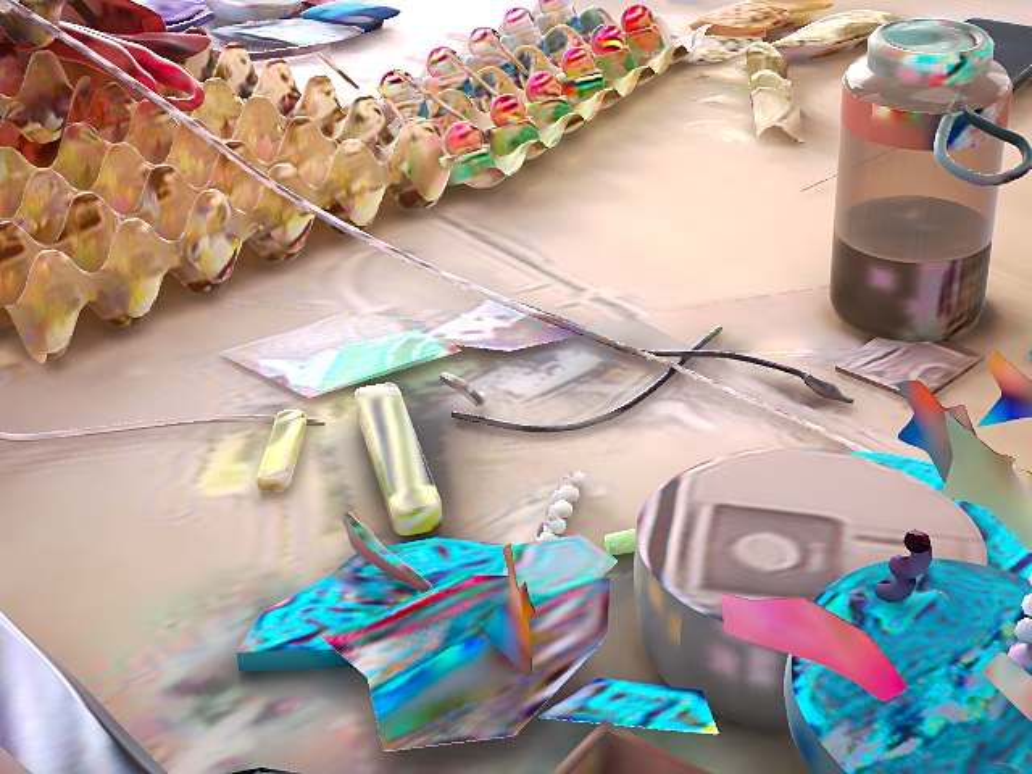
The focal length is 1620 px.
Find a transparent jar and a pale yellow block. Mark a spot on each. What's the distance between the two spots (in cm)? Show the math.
Transparent jar: pixel (950, 139), depth ≈ 76.7 cm
Pale yellow block: pixel (403, 500), depth ≈ 70.6 cm
Difference in the image plane ≈ 30.4 cm
Depth difference = 76.7 - 70.6 = 6.1 cm
Distance = √(difference in the image plane² + depth difference²) = √(30.4² + 6.1²) = 31.0 cm
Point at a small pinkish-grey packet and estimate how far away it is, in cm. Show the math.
Location: (881, 357)
Edge pixels: (835, 364), (967, 371)
Apparent size = √((967 - 835)² + (371 - 364)²) = 132 px
Actual size ≈ 6.4 cm
Distance from the camera = focal length · actual size / apparent size = 1620 · 6.4 / 132 = 78.5 cm
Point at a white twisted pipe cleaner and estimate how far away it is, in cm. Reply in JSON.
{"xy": [571, 478], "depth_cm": 72.4}
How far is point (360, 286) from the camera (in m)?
0.91
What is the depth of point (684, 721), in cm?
57.2
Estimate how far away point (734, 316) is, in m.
0.86
